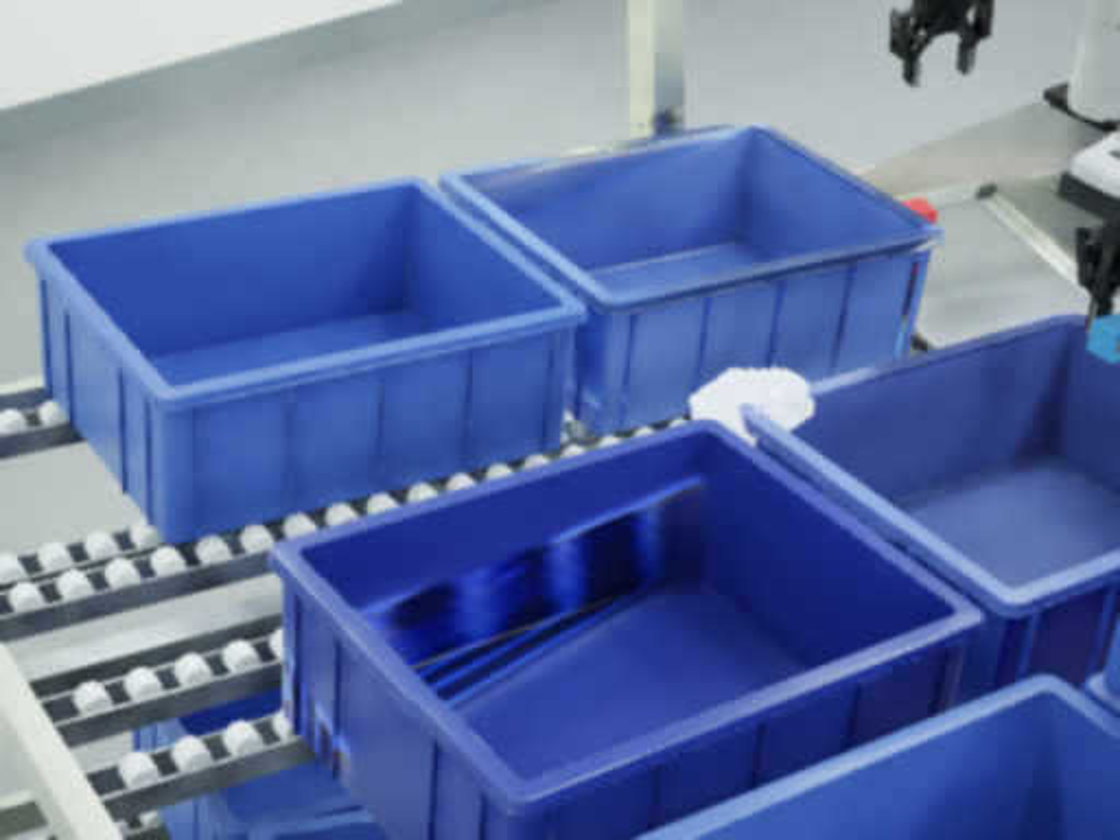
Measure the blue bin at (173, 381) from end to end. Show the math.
True span ~ 55.3 cm
Edge pixels: (52, 400), (586, 311)
Apparent span = sqrt((586 - 52)**2 + (400 - 311)**2) = 541 px
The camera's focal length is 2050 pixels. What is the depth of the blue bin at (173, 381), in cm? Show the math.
Distance = focal length * true span / apparent span = 2050 * 55.3 / 541 = 209.5 cm
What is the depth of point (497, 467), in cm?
212.2
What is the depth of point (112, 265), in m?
2.16
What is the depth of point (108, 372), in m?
1.98
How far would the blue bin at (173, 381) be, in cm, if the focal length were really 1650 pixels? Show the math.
Distance = focal length * true span / apparent span = 1650 * 55.3 / 541 = 168.7 cm
